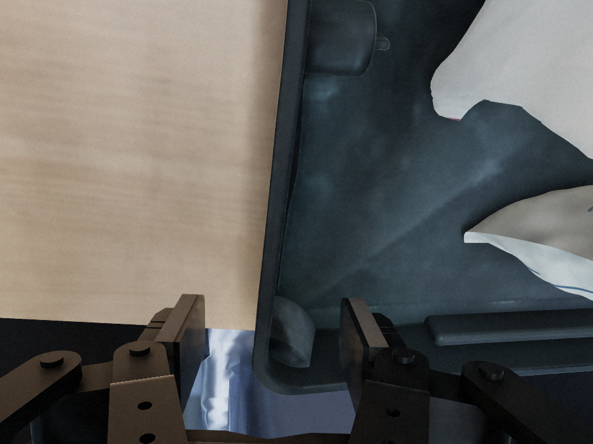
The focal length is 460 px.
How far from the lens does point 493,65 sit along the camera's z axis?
11.8 centimetres

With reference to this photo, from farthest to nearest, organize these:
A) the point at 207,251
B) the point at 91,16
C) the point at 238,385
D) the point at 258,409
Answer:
the point at 238,385, the point at 258,409, the point at 207,251, the point at 91,16

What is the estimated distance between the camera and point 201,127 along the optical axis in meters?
0.153

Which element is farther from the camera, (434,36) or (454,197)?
(454,197)

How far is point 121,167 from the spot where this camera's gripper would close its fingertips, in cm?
7.4

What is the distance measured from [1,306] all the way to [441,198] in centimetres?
17.8

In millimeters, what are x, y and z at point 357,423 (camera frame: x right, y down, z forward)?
(10, 34, 79)

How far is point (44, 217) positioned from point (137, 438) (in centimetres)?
11.4

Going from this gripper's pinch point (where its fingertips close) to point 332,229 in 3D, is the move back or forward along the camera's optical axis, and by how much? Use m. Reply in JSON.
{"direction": "forward", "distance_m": 0.028}

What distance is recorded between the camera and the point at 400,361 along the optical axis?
109 millimetres

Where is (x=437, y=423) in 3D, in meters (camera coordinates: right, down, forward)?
(0.032, 0.045, 0.106)

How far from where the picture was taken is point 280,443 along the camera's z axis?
83 mm

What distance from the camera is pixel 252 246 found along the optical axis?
0.605ft

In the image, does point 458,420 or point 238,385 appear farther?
point 238,385

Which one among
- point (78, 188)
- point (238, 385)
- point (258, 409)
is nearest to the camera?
point (78, 188)

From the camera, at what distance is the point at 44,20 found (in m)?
0.127

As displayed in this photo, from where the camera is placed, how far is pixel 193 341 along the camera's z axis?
0.446 feet

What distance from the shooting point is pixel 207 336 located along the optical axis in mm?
446

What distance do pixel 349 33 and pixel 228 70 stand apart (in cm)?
4.1

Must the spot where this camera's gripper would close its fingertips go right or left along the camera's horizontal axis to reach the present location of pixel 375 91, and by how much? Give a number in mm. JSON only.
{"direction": "right", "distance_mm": 34}

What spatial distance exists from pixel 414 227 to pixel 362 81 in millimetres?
67

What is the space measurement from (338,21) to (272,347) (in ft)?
0.393

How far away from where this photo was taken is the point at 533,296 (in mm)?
224

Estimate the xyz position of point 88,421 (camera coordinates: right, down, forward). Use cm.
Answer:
(-4.7, 4.5, 10.2)

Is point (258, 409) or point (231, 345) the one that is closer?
point (258, 409)

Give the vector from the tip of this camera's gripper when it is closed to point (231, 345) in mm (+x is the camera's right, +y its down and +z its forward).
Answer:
(-55, 85, 298)
